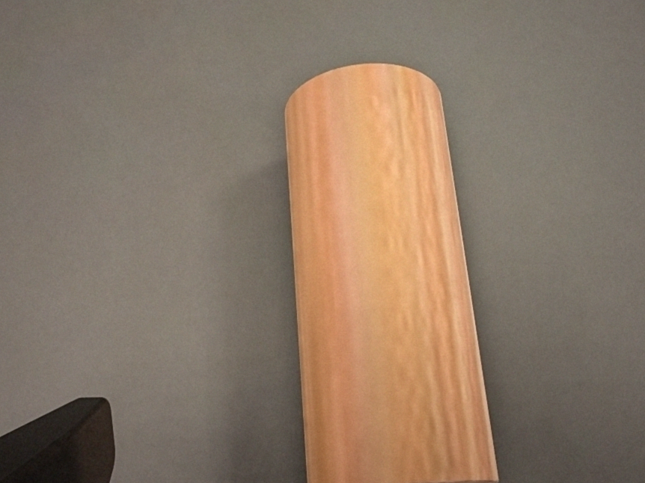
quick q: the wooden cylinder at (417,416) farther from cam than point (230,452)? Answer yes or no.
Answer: no
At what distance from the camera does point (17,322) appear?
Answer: approximately 19.5 centimetres
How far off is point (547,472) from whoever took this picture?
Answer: approximately 20.2 centimetres
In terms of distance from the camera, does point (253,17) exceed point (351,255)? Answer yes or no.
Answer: yes
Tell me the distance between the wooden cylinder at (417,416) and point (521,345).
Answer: approximately 6.8 centimetres
